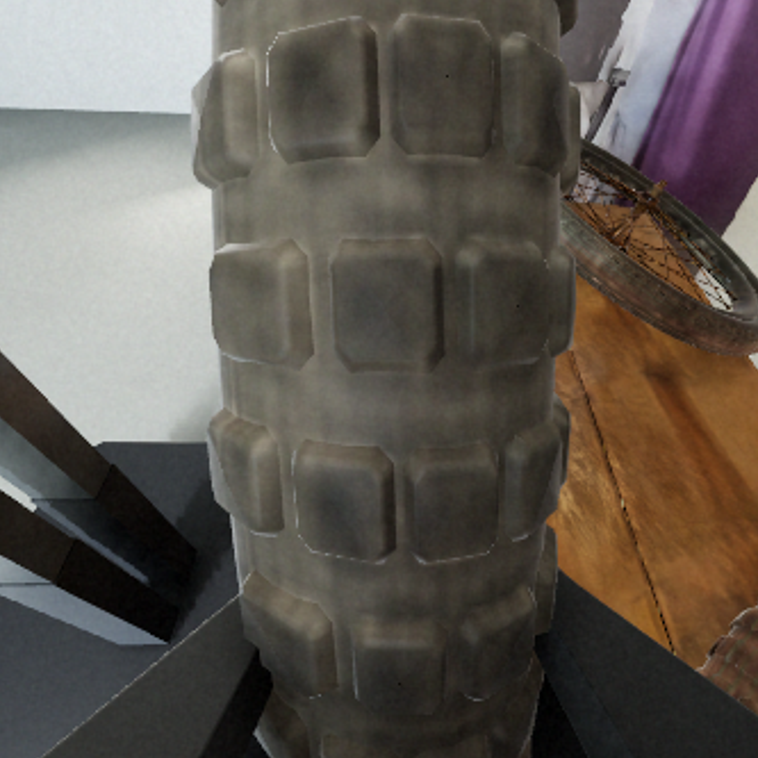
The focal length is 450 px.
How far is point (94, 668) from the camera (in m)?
0.721
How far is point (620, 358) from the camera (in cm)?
59.2
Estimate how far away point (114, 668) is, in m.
0.722
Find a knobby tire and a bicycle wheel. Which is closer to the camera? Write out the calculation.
Knobby tire: at (404, 417), depth ≈ 4.5 cm
Bicycle wheel: at (747, 297), depth ≈ 65.3 cm
Comparison: 4.5 < 65.3
Answer: knobby tire
